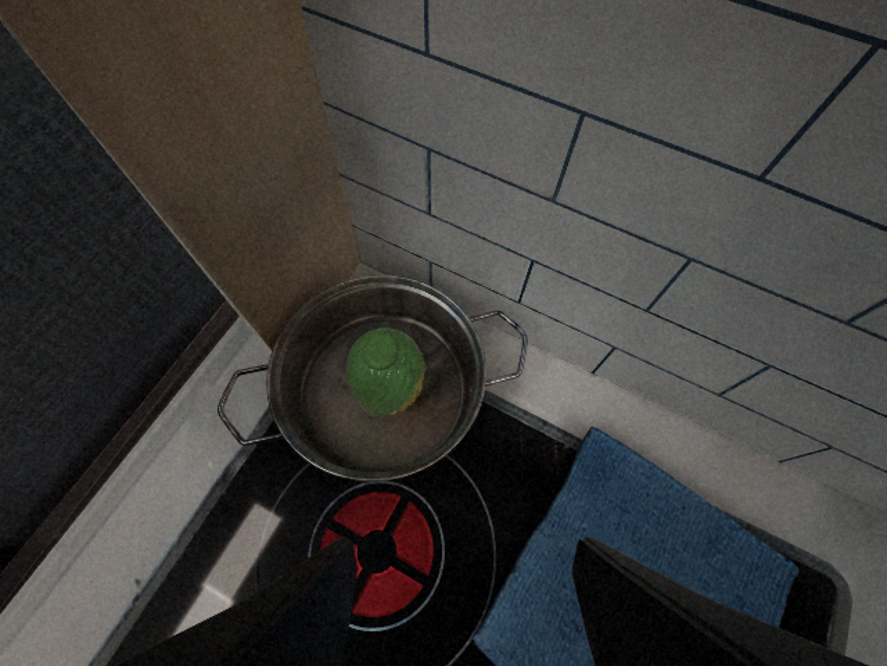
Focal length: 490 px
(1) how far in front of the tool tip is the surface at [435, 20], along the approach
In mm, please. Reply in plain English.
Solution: Along the gripper's pointing direction, the surface at [435, 20] lies ahead of the fingertips by 96 millimeters.
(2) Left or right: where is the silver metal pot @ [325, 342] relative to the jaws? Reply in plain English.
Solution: Aligning the TCP with the silver metal pot @ [325, 342] requires a shift to the left.
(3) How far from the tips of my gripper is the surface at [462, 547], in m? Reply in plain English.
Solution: The gap from the gripper tips to the surface at [462, 547] is around 0.130 meters.
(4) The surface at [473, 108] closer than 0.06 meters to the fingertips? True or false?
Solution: false
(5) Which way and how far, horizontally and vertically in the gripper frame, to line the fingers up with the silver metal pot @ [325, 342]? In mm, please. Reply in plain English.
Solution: In the gripper's own frame, pointing the fingers straight at the silver metal pot @ [325, 342] calls for a shift of 68 millimeters to the left and 48 millimeters down.
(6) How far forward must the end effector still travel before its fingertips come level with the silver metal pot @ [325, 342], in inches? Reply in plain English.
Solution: Counting only the direction the gripper points, the silver metal pot @ [325, 342] is ahead of the jaw tips by 6.2 inches.
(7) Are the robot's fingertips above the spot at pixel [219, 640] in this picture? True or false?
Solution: True.
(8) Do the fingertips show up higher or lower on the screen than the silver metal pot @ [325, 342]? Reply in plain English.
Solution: The fingertips are lower in the frame.
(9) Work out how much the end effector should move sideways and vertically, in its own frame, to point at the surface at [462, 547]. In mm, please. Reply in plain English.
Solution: The sideways and vertical offset from the gripper's axis to the surface at [462, 547] is 4 millimeters to the right and 106 millimeters down.
